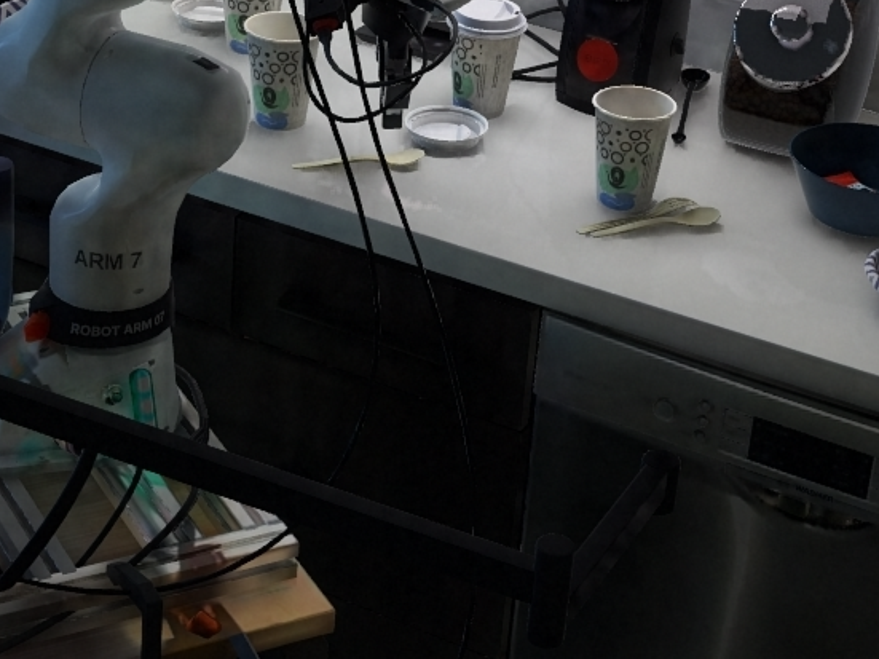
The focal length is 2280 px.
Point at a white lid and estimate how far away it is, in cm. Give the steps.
Position in the image: (460, 128)
Edges: (406, 128), (488, 128)
Span in pixels = 488 − 406 = 82 px
True span ≈ 9.2 cm
Distance = focal length × true span ÷ span in pixels = 2280 × 9.2 ÷ 82 = 255.8 cm
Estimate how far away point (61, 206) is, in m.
2.038
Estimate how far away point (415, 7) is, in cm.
234.0
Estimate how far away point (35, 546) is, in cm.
191.1
